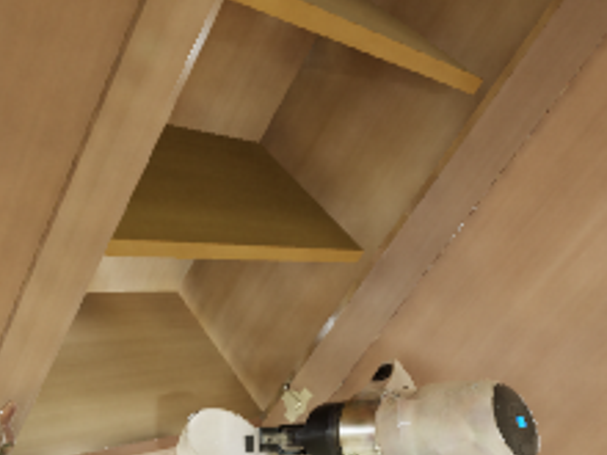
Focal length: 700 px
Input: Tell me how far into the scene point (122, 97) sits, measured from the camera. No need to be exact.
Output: About 48cm.
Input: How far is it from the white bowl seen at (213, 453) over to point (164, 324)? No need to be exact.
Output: About 30cm.
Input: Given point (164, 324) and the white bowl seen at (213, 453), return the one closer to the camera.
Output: The white bowl seen at (213, 453).
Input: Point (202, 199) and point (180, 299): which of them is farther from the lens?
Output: Point (180, 299).
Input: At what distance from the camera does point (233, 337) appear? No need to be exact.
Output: About 110cm.
